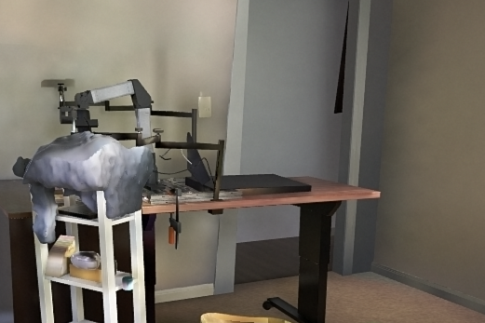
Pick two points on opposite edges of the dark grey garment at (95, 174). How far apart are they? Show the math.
Physical size ≈ 41.7 cm
Edges: (31, 198), (152, 154)
Apparent size = √((152 − 31)² + (198 − 154)²) = 129 px
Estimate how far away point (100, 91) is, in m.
2.54
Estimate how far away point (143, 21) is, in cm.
322.4
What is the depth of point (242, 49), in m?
3.50
